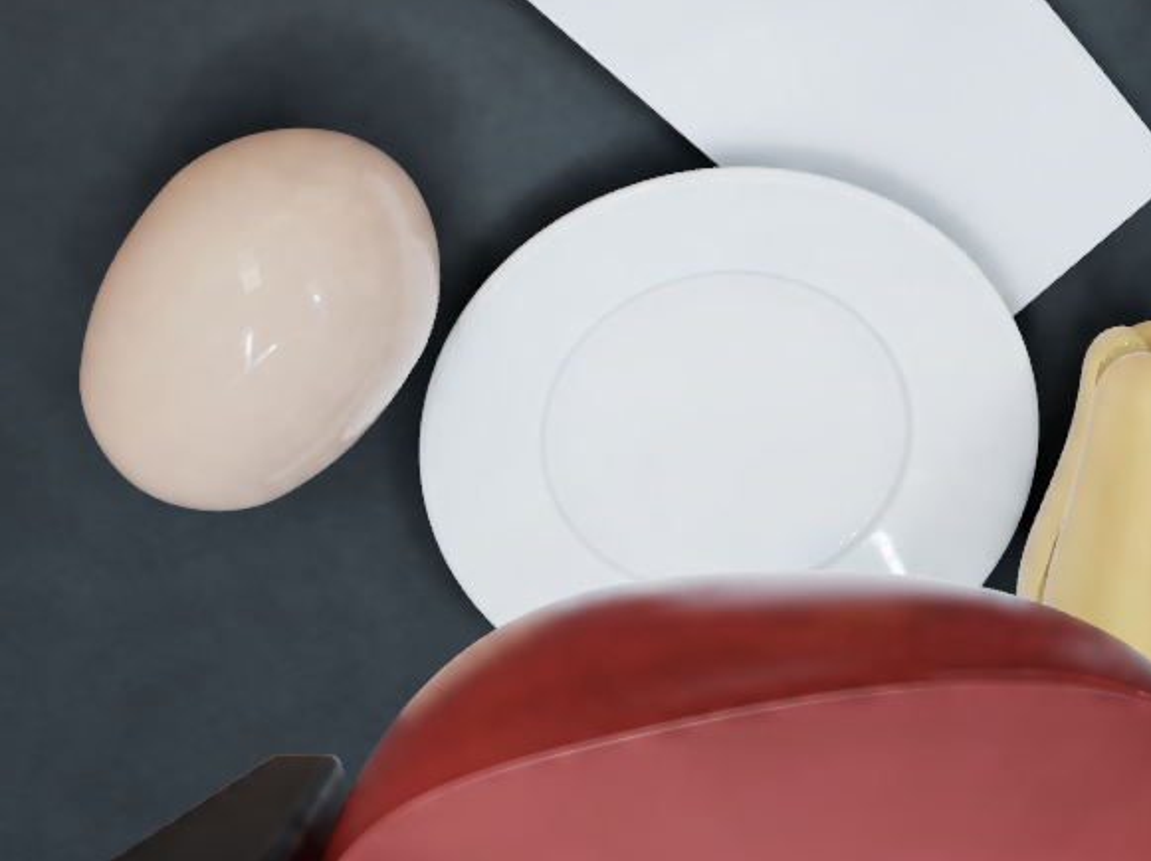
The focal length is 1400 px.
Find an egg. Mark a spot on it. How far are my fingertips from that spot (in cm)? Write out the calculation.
Where the fingertips would meet: pixel (703, 838), depth ≈ 8.6 cm
Egg: pixel (262, 386), depth ≈ 17.9 cm
Ahead = object depth - fingertip depth = 17.9 - 8.6 = 9.3 cm
Right of the fingertips ≈ -5.1 cm
Down from the fingertips ≈ -1.8 cm
Total distance = √(ahead² + right² + down²) = √(9.3² + (-5.1)² + (-1.8)²) = 10.8 cm
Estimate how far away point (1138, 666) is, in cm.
6.4
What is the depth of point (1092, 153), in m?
0.22
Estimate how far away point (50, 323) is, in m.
0.22
